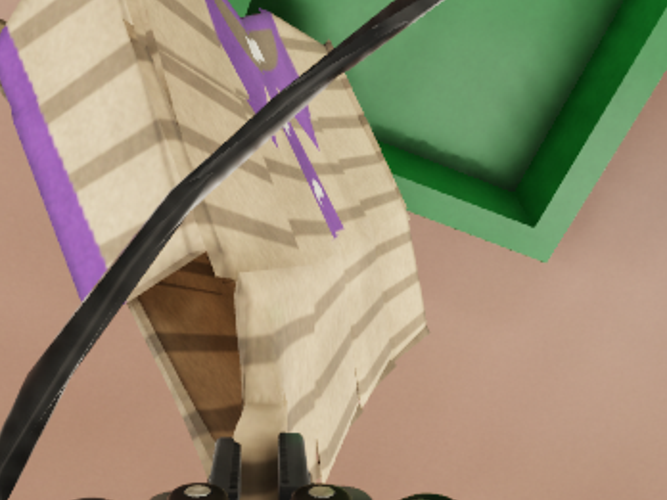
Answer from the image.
Q1. How much distance separates the camera from the spot at <255, 401>? (Unit: cm)
A1. 20.2 centimetres

Q2. which of the spot at <399, 476> and the spot at <87, 113> does the camera see from farther away
A2. the spot at <399, 476>

Q3. How far does the camera sit from the spot at <22, 81>? (Unit: cm)
A3. 25.8 centimetres

Q4. Distance from camera: which is greater, the spot at <351, 188> or the spot at <171, 68>?
A4. the spot at <351, 188>

Q5. Could you estimate how far the spot at <37, 175> is from the camera? (Unit: cm)
A5. 25.3 centimetres

